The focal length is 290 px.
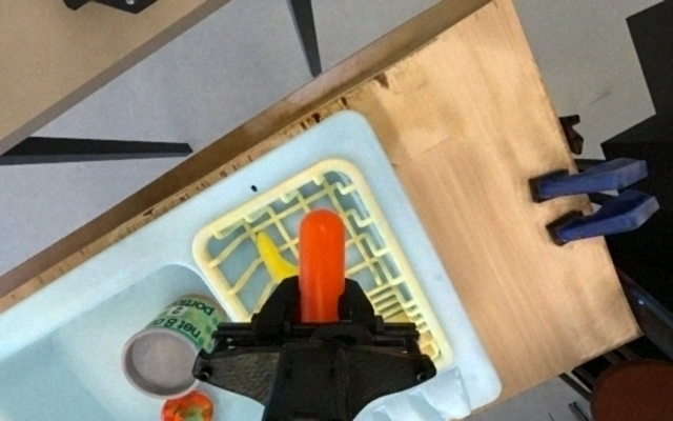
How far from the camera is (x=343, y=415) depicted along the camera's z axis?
0.292ft

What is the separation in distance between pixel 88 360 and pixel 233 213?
0.254 m

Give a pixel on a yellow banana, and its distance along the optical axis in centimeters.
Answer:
(284, 269), 23.3 centimeters

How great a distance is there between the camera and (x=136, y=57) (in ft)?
0.936

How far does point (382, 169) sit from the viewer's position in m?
0.196

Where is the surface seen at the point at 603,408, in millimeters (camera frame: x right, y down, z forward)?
(645, 480, 700)

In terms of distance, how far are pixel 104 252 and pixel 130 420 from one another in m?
0.223

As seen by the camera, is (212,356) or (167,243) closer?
(212,356)

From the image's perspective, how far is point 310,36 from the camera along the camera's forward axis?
0.635 metres

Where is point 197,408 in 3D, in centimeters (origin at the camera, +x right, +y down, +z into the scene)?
(-13.1, 18.6, 27.1)

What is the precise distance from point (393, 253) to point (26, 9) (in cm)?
39.4

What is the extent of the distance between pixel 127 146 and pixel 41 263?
481 millimetres

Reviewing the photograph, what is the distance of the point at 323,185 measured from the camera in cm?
25.2

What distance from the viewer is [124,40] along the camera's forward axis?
27.2 centimetres

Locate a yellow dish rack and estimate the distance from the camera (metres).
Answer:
[202,245], 0.199 metres

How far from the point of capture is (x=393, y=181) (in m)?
0.198

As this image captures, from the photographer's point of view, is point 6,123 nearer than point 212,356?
No

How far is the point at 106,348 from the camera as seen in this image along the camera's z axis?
0.948 feet

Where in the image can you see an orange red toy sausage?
(326, 228)

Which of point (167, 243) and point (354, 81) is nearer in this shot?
point (167, 243)
